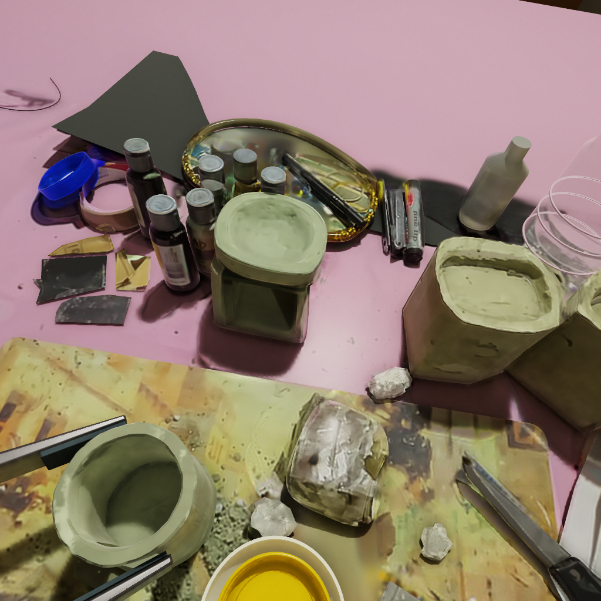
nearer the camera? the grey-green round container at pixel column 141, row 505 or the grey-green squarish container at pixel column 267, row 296 the grey-green round container
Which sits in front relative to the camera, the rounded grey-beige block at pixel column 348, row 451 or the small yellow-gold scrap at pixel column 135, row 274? the rounded grey-beige block
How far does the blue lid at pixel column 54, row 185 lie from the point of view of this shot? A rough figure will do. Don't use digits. thirty-nine centimetres
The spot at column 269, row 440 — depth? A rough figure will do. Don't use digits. thirty centimetres
